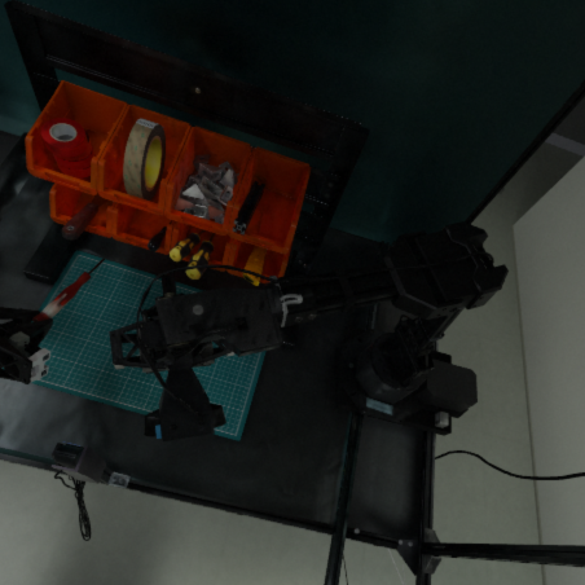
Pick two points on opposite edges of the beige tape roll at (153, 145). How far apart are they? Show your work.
Physical size ≈ 11.3 cm
Edges: (139, 197), (150, 120)
Apparent size = √((150 − 139)² + (197 − 120)²) = 78 px
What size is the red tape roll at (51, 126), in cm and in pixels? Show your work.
Physical size ≈ 6.0 cm
Edges: (44, 142), (85, 132)
Apparent size = √((85 − 44)² + (142 − 132)²) = 42 px
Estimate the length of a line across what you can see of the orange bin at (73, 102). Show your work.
Physical size ≈ 16.5 cm
Edges: (55, 182), (87, 89)
Apparent size = √((87 − 55)² + (182 − 89)²) = 98 px
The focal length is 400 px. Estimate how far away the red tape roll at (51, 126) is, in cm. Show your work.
Depth = focal length × physical size / apparent size = 400 × 6.0 / 42 = 57.1 cm
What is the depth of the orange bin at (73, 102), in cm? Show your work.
Depth = focal length × physical size / apparent size = 400 × 16.5 / 98 = 67.3 cm
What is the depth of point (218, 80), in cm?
60.8
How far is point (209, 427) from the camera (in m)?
0.456
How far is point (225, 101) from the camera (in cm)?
63.4
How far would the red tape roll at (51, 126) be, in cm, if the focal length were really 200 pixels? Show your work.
Depth = focal length × physical size / apparent size = 200 × 6.0 / 42 = 28.6 cm
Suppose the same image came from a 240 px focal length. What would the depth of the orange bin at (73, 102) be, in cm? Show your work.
Depth = focal length × physical size / apparent size = 240 × 16.5 / 98 = 40.4 cm
